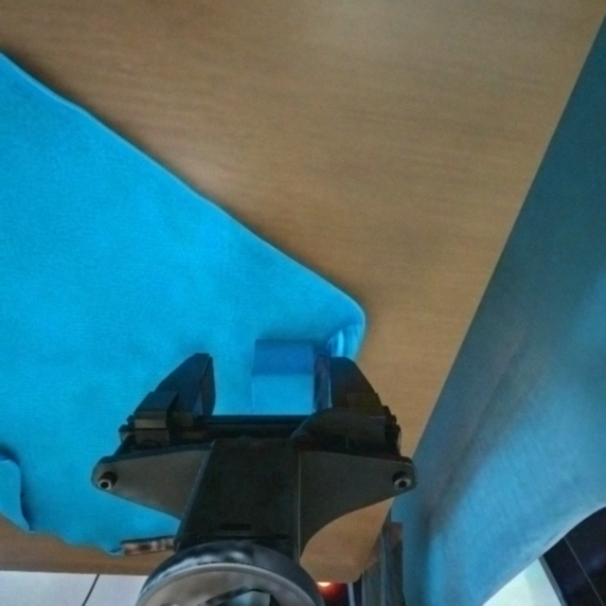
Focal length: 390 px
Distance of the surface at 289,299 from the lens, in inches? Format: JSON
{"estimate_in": 7.6}
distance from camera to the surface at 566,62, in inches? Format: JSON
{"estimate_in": 5.7}
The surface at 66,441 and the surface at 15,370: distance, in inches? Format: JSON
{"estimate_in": 2.3}
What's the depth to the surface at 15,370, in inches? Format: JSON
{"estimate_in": 8.3}
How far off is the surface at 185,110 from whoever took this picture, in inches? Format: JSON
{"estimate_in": 5.9}
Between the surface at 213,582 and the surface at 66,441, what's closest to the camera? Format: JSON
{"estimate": "surface at 213,582"}
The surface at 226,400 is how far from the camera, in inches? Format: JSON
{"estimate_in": 8.9}
